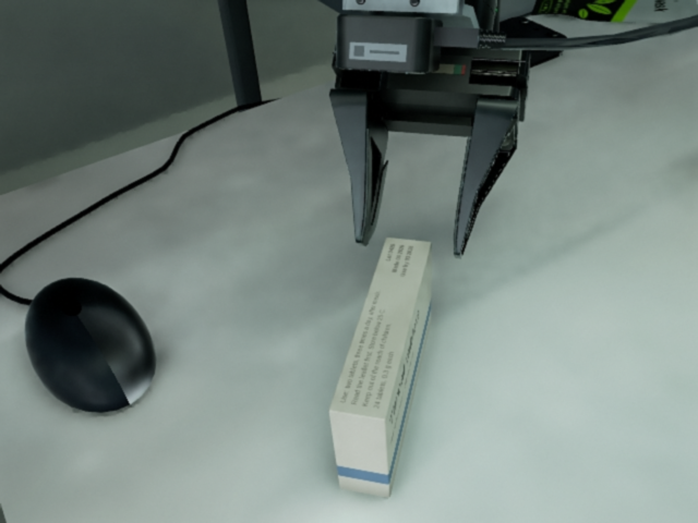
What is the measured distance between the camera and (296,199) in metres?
0.532

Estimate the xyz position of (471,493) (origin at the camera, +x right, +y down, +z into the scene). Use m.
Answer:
(0.058, 0.110, 0.344)

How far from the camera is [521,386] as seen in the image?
15.35 inches

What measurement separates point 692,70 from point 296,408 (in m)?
0.479

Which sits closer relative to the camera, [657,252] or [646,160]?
[657,252]

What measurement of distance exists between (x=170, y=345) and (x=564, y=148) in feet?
1.081

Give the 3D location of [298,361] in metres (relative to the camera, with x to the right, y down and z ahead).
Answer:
(-0.029, 0.057, 0.414)

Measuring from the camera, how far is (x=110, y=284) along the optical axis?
0.475 meters

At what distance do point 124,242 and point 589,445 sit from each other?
1.085ft

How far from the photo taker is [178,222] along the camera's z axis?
521 mm

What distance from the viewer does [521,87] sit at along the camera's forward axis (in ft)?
1.227

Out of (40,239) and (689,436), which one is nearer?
(689,436)

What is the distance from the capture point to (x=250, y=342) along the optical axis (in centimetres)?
42.8

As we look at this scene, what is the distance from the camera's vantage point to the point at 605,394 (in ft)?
1.252

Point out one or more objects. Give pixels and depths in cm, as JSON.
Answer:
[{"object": "white medicine carton", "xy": [404, 318], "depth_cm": 34.8}, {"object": "black computer mouse", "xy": [75, 342], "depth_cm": 39.6}]

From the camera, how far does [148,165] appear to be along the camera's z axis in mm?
582

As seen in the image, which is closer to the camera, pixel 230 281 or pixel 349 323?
pixel 349 323

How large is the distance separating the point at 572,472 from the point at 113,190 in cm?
38.9
